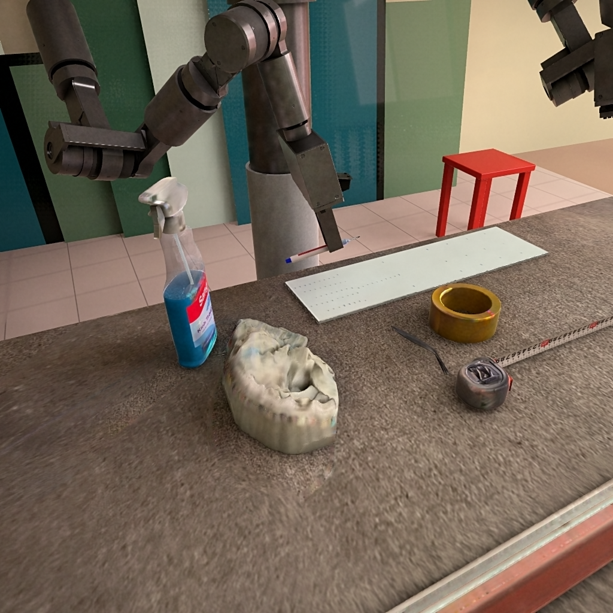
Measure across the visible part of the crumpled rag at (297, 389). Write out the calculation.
True size ≈ 15.7 cm
Edges: (222, 381), (338, 394)
Size in pixels = √((338 − 222)² + (394 − 381)²) = 117 px
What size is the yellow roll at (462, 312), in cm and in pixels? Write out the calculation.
True size ≈ 10.0 cm
Edges: (430, 306), (497, 320)
Size in pixels = √((497 − 430)² + (320 − 306)²) = 68 px
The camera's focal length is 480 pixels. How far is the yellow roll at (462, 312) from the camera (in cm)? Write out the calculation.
Distance = focal length × true size ÷ size in pixels = 480 × 10.0 ÷ 68 = 70.6 cm
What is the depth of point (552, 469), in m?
0.542
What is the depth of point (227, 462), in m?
0.563
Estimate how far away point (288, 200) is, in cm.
103.9
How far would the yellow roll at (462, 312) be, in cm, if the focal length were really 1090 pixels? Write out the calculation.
Distance = focal length × true size ÷ size in pixels = 1090 × 10.0 ÷ 68 = 160.3 cm
